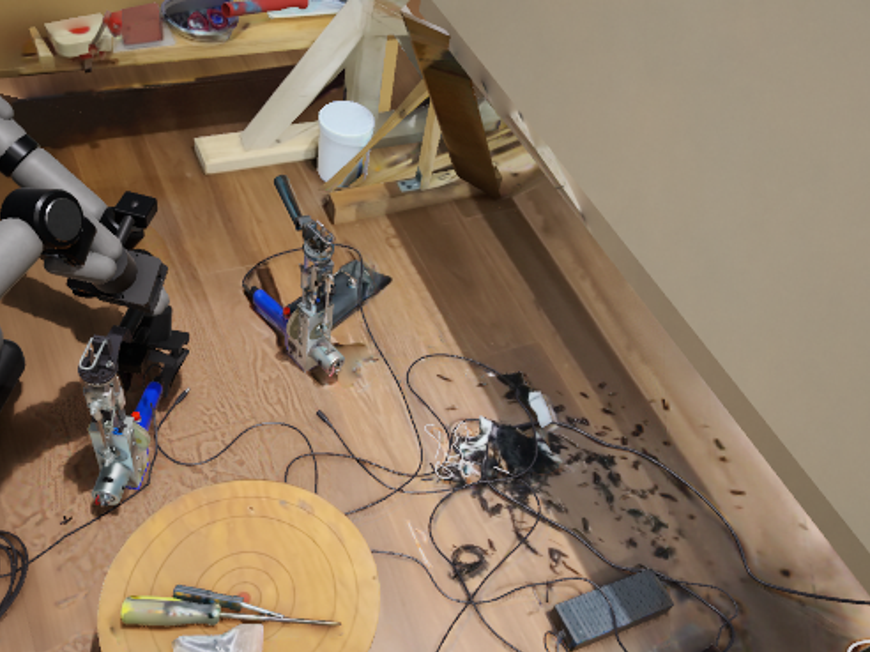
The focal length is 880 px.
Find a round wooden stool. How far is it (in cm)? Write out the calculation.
Pixel: (177, 545)
Edges: (101, 592), (380, 592)
Size in pixels = 380 - 101 = 279 px
Actual size ≈ 34.5 cm
Depth = focal length × actual size / size in pixels = 880 × 34.5 / 279 = 108.8 cm
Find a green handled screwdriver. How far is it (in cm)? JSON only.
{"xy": [158, 606], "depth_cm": 106.8}
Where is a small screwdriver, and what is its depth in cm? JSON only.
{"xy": [193, 594], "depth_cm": 110.1}
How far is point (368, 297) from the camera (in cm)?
166.4
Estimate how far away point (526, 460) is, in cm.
150.3
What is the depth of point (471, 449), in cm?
149.7
